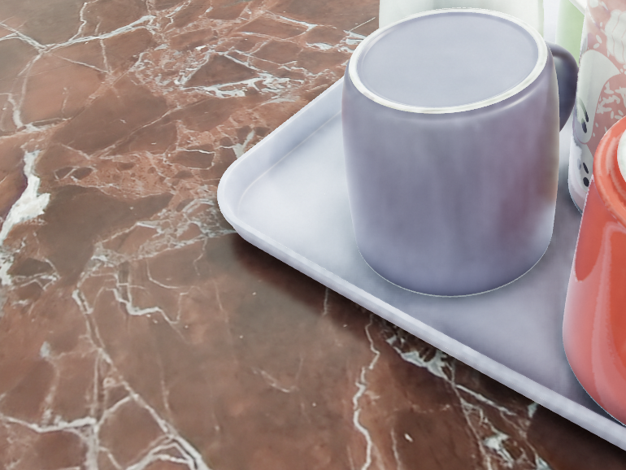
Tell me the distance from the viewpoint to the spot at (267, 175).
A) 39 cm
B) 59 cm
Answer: A)
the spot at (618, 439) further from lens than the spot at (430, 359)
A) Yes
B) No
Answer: B)
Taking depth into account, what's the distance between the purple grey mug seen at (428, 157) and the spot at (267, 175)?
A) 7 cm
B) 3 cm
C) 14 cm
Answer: C)
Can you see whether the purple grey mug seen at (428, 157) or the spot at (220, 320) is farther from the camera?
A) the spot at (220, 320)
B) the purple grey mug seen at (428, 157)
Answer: A)
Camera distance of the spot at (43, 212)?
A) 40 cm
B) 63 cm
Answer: A)
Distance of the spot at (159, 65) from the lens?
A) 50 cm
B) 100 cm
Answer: A)
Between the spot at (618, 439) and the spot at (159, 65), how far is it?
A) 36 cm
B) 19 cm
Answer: A)
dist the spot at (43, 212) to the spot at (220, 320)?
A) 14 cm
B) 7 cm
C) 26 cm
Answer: A)
